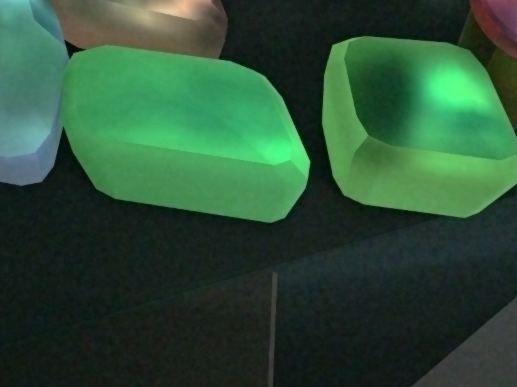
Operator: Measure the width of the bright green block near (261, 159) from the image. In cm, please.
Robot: About 5.8cm.
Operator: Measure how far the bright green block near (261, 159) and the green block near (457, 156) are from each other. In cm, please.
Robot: About 4.7cm.
